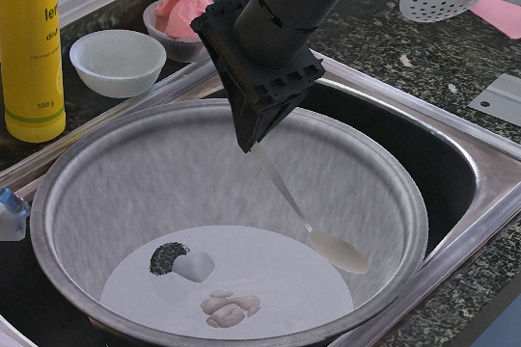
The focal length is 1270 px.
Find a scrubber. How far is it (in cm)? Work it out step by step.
Position in the image: (170, 254)
Edges: (151, 256), (214, 266)
Size in pixels = √((214 - 151)² + (266 - 256)²) = 64 px
True size ≈ 6.2 cm
Distance = focal length × true size / size in pixels = 1270 × 6.2 / 64 = 123.0 cm
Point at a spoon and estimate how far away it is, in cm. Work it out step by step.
Position in the image: (349, 261)
Edges: (311, 234), (367, 271)
Size in pixels = √((367 - 311)² + (271 - 234)²) = 67 px
True size ≈ 5.9 cm
Distance = focal length × true size / size in pixels = 1270 × 5.9 / 67 = 111.8 cm
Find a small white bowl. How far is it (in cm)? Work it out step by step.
Position in the image: (136, 53)
Edges: (72, 64), (164, 64)
Size in pixels = 164 - 72 = 92 px
True size ≈ 9.1 cm
Distance = focal length × true size / size in pixels = 1270 × 9.1 / 92 = 125.6 cm
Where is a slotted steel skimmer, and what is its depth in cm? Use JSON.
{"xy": [405, 3], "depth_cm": 148.8}
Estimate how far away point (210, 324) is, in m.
1.172
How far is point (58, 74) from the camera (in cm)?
118.4
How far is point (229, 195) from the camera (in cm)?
128.6
